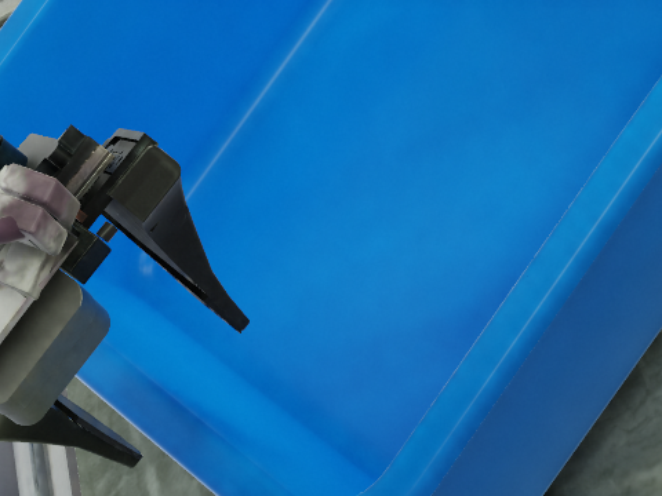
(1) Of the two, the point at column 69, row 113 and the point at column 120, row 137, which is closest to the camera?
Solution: the point at column 120, row 137
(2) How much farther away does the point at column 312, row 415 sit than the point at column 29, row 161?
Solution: around 21.9 cm
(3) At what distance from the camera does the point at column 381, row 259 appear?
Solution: around 85.7 cm
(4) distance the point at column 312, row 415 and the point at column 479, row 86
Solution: around 16.1 cm
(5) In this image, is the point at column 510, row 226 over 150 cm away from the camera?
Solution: no
